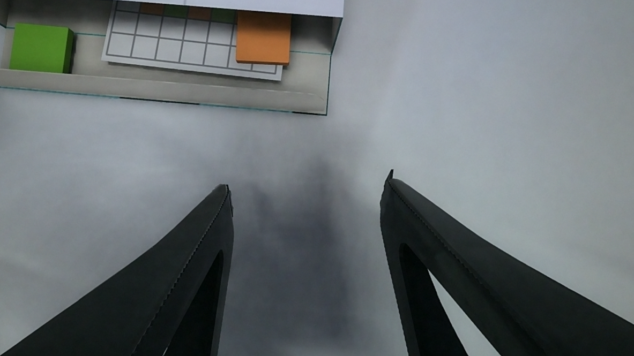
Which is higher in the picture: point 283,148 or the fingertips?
point 283,148

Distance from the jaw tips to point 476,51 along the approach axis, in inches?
3.7

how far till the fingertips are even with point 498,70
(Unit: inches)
3.4

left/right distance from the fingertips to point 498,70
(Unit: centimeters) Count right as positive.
10.2

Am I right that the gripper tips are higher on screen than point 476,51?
no

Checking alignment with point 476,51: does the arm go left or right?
right

